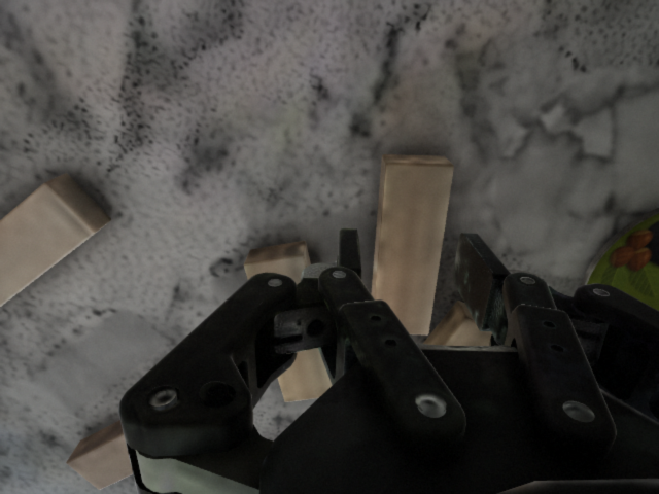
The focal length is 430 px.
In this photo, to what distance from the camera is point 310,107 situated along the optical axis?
16.2cm

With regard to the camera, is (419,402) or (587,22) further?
(587,22)

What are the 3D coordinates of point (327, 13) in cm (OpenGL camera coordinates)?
(-0.1, 8.1, -14.8)

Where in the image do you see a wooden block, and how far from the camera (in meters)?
(397, 241), 0.167 meters

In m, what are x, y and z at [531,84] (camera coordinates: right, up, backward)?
(0.075, 0.060, -0.157)

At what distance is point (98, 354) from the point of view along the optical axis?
21.1 centimetres

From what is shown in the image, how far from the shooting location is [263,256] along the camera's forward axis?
176mm

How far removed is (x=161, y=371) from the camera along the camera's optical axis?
85mm

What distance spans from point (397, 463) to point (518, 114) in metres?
0.14

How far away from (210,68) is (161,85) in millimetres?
20

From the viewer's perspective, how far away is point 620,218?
0.18 metres

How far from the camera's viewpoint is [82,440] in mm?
232

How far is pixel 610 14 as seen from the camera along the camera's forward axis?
14.8cm

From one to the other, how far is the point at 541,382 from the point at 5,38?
0.651ft

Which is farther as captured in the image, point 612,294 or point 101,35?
point 101,35

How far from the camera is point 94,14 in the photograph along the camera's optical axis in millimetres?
149

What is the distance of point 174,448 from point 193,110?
0.12 metres
